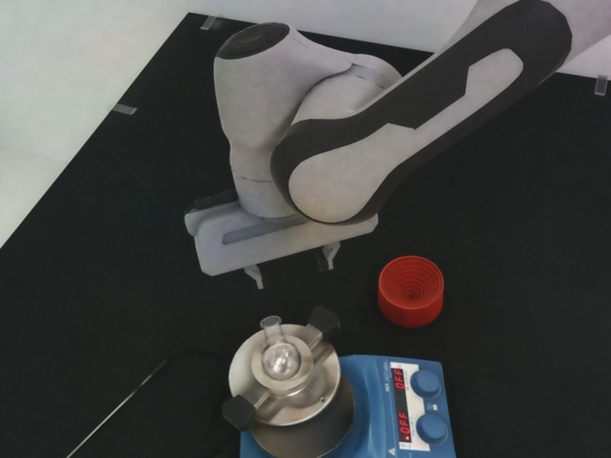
camera-to-red round flask stand @ (417,299) minus camera-to-silver metal heating block @ (278,406)? No need to be exact. -> 17 cm.
delta depth pixel (140,205) vs the thin metal rod @ (89,436)? No need to be exact. -> 27 cm.
Give the 3D distance separating the thin metal rod @ (89,436) and pixel (495,66). No need to be exact. -> 75 cm.
So how far away from us is pixel (353,424) in this picture? No need to be exact. -> 89 cm.
What's the depth of the clear glass round-bottom flask @ (275,360) in this frame? No need to be exact. -> 87 cm.
More than 60 cm between the camera and pixel (545,182)? Return a boolean. -> True
Is pixel (495,66) less than 20 cm away from where the picture was taken? Return a boolean. -> False
